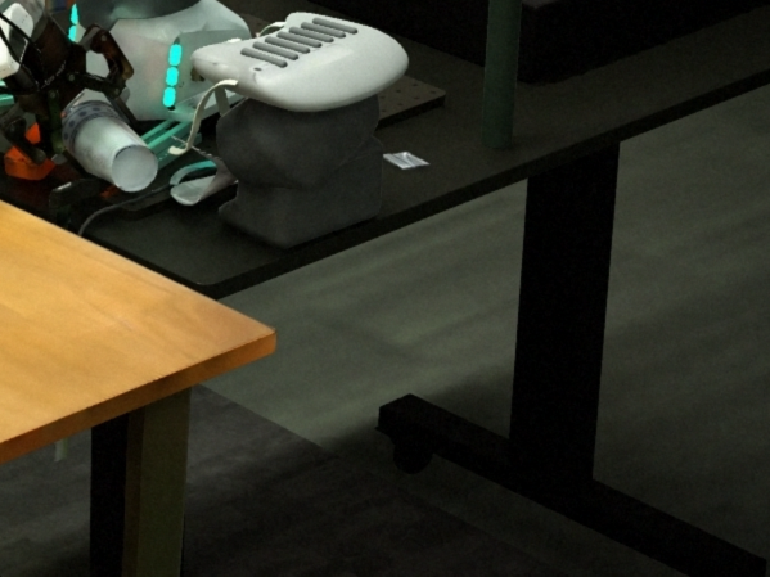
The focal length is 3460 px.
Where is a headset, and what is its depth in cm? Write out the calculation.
Position in the image: (310, 179)
Endpoints: (261, 240), (306, 12)
Size in pixels = sqrt((306 - 261)^2 + (240 - 12)^2) = 232 px
Actual size: about 22.2 cm
Depth = focal length * actual size / size in pixels = 3460 * 22.2 / 232 = 331.1 cm
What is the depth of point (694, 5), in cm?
381.5
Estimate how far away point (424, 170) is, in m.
3.447
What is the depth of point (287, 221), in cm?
324.4
